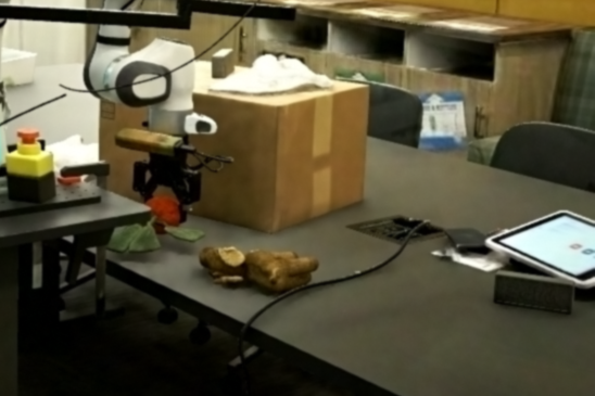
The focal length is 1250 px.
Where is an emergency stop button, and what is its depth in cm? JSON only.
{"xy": [27, 169], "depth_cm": 206.3}
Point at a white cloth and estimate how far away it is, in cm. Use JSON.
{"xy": [286, 77], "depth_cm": 259.0}
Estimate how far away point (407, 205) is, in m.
2.73
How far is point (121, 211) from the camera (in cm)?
208.1
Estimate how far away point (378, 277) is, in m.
2.24
